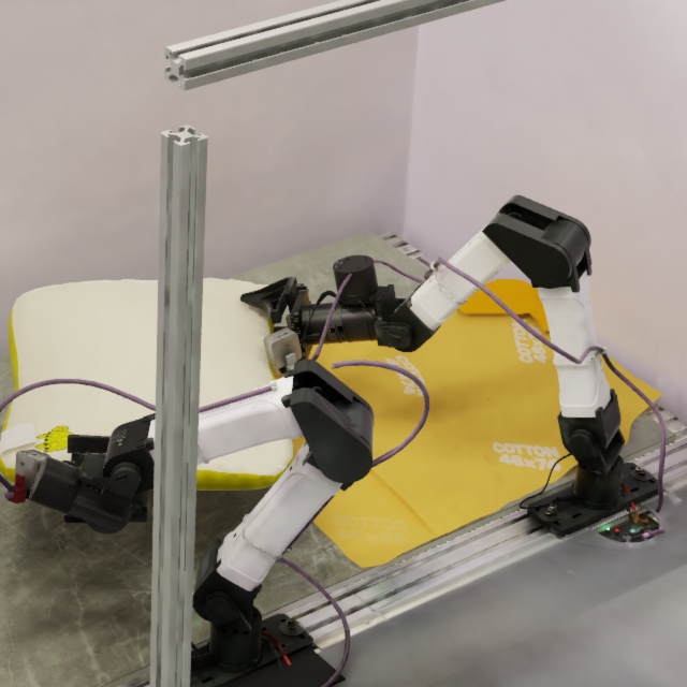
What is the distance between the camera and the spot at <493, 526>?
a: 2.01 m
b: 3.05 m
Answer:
b
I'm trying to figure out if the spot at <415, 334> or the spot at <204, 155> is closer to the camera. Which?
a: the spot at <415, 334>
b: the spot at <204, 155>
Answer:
b
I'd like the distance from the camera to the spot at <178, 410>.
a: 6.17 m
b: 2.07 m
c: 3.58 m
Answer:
b
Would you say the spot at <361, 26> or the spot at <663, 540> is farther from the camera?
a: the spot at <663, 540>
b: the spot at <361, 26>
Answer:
a
